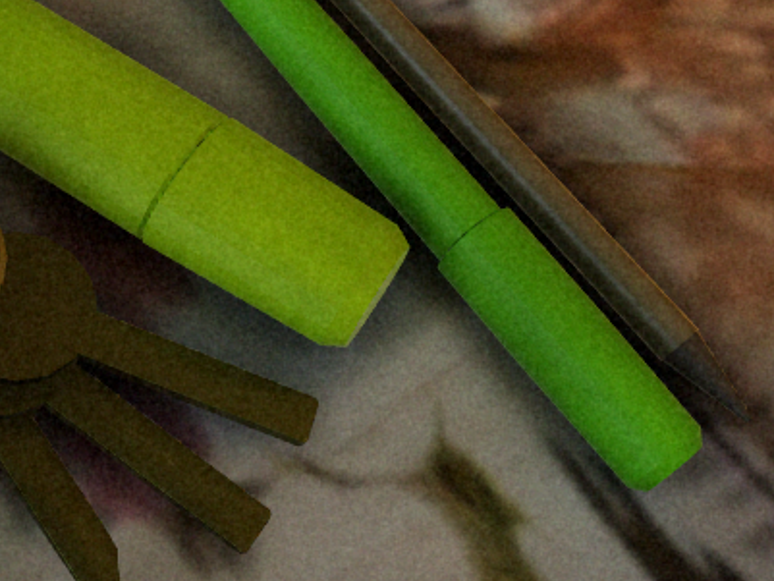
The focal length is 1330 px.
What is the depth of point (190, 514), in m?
0.18
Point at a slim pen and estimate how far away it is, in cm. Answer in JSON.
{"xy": [435, 82], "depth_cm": 21.1}
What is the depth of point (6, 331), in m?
0.18
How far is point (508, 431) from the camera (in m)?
0.19
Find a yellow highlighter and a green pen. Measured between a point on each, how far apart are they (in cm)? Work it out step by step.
Yellow highlighter: at (62, 70), depth ≈ 19.2 cm
Green pen: at (288, 24), depth ≈ 20.7 cm
Gap in the image plane ≈ 3.4 cm
Depth gap = 20.7 − 19.2 = 1.5 cm
Straight-line distance = √(gap in the image plane² + depth gap²) = √(3.4² + 1.5²) = 3.7 cm
